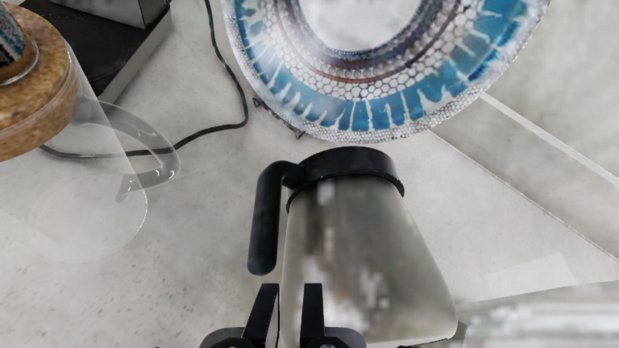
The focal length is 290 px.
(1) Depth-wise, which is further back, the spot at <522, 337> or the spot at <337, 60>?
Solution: The farther one is the spot at <337, 60>.
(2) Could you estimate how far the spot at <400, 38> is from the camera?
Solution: It's about 0.373m away.
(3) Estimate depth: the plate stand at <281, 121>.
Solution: It's about 0.422m away.
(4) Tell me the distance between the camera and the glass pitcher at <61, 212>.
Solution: The depth is 0.216m.
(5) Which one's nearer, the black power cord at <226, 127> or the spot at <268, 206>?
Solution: The spot at <268, 206> is closest.
